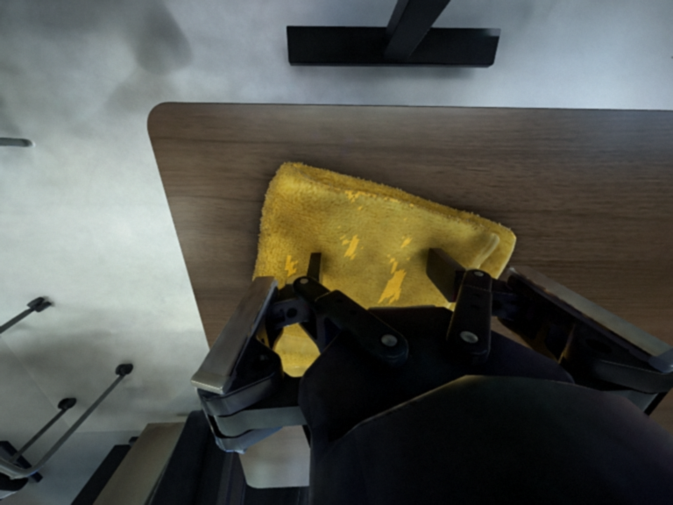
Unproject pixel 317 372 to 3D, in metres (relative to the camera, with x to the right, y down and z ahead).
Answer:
(-0.006, 0.037, 0.070)

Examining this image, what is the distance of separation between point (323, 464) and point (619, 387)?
92 millimetres

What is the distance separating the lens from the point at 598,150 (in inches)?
6.03

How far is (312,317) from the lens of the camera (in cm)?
12.0

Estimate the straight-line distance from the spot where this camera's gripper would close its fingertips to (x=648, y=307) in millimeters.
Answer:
269

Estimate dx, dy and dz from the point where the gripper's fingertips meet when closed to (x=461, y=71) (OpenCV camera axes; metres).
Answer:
(0.369, -0.577, 0.542)

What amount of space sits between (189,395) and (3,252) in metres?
1.023

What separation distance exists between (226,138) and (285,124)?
3.8 cm

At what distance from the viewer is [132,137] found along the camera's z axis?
0.760 m

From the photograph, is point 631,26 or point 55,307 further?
point 55,307

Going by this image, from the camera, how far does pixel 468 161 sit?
0.502ft

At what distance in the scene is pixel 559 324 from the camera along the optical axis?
0.090 meters

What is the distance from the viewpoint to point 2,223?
33.90 inches

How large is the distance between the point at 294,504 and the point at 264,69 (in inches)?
60.11

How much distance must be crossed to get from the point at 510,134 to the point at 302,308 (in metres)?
0.172

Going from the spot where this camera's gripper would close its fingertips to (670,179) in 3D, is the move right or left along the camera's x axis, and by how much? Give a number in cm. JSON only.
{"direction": "right", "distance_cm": 21.4}

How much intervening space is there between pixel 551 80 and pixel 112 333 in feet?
6.695

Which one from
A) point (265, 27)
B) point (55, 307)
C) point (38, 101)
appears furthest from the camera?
point (55, 307)

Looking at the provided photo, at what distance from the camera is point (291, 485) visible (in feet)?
1.013

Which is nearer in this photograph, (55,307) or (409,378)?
(409,378)

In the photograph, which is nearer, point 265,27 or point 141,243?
point 265,27

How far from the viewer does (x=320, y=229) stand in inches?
5.43

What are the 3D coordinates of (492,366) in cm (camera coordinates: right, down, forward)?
(4.8, 3.5, 6.9)

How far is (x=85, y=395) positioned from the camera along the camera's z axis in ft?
4.082

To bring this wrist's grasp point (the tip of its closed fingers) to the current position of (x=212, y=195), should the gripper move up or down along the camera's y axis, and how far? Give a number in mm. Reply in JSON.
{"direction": "up", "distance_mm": 43}

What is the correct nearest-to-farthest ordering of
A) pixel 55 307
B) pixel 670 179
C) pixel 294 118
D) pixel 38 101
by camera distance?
1. pixel 294 118
2. pixel 670 179
3. pixel 38 101
4. pixel 55 307

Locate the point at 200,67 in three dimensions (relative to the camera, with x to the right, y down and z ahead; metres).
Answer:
(-0.419, -0.567, 0.692)
